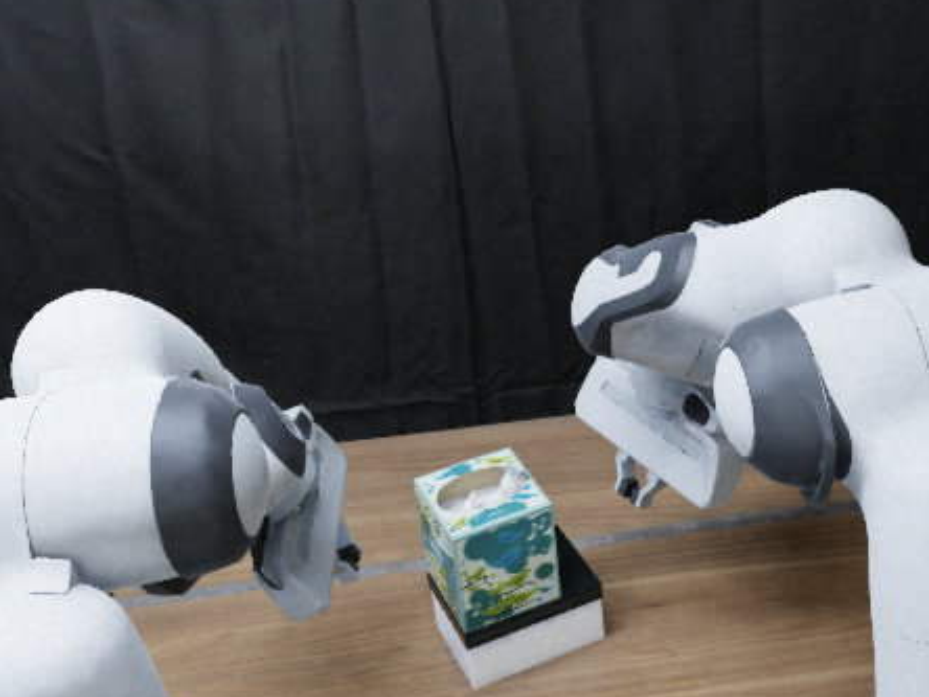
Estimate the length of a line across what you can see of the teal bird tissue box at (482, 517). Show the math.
True size ≈ 16.7 cm
Edges: (462, 462), (517, 612)
Size in pixels = √((517 − 462)² + (612 − 462)²) = 160 px
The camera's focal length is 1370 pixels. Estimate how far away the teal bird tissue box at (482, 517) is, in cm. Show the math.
Distance from the camera = focal length × true size / size in pixels = 1370 × 16.7 / 160 = 143.0 cm
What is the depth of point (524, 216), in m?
1.706
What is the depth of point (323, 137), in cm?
163.0
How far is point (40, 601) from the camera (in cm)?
67.8
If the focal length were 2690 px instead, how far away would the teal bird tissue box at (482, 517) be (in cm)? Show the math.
Distance from the camera = focal length × true size / size in pixels = 2690 × 16.7 / 160 = 280.8 cm
